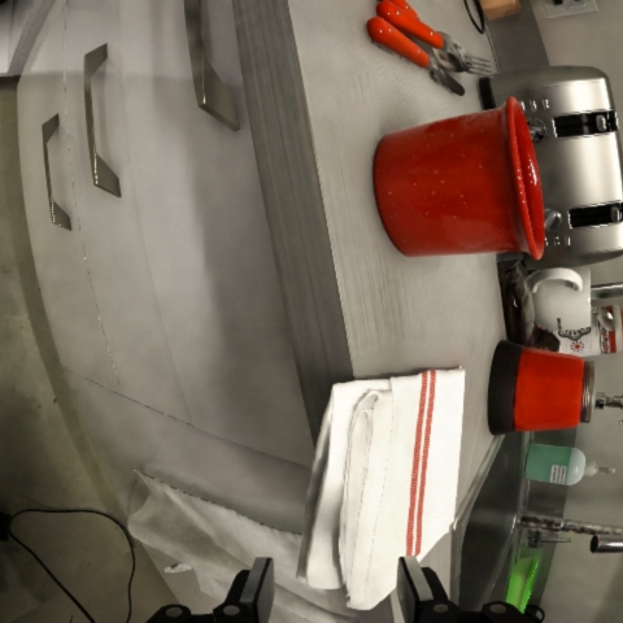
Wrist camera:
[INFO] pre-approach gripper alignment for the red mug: right: 5.2 cm, up: 18.5 cm
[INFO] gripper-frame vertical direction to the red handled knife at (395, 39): up
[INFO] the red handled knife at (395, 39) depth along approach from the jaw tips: 4.3 cm
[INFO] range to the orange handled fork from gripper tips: 34.0 cm
